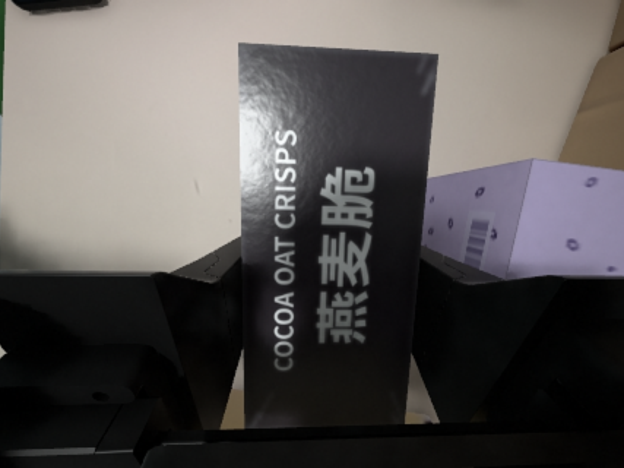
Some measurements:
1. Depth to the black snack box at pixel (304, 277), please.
From the lens, the black snack box at pixel (304, 277) is about 7.5 centimeters away.
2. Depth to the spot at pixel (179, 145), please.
From the lens, the spot at pixel (179, 145) is about 21.5 centimeters away.
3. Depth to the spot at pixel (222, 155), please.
From the lens, the spot at pixel (222, 155) is about 21.8 centimeters away.
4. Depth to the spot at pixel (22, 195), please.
From the lens, the spot at pixel (22, 195) is about 21.4 centimeters away.
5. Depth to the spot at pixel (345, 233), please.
From the lens, the spot at pixel (345, 233) is about 7.4 centimeters away.
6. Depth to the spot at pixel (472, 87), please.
From the lens, the spot at pixel (472, 87) is about 22.2 centimeters away.
